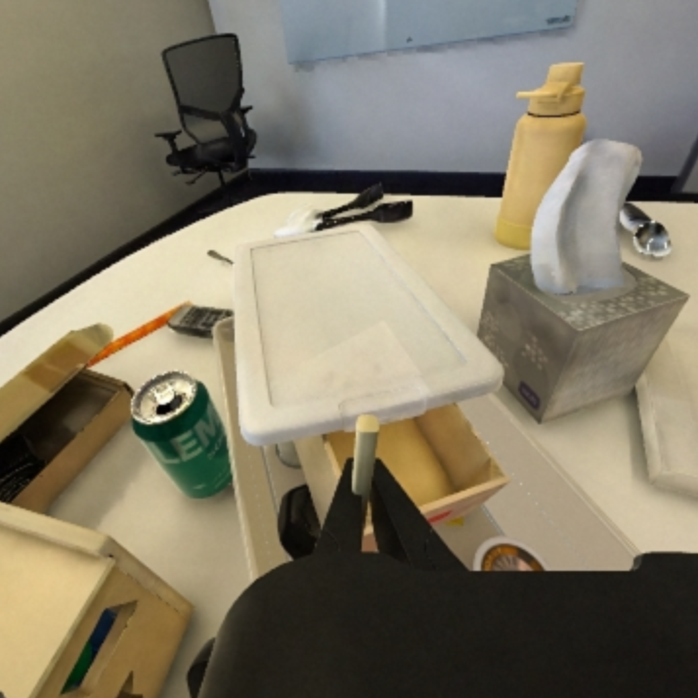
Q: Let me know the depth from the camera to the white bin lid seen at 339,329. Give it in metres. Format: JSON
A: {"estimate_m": 0.332}
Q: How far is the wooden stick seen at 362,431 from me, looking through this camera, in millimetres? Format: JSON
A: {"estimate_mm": 97}
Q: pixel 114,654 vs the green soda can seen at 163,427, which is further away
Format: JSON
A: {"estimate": "green soda can seen at 163,427"}
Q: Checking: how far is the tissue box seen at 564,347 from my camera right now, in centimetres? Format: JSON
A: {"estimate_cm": 32.5}
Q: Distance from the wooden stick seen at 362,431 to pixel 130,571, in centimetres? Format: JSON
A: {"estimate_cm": 21.3}
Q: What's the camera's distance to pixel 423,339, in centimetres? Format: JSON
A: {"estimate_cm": 31.8}
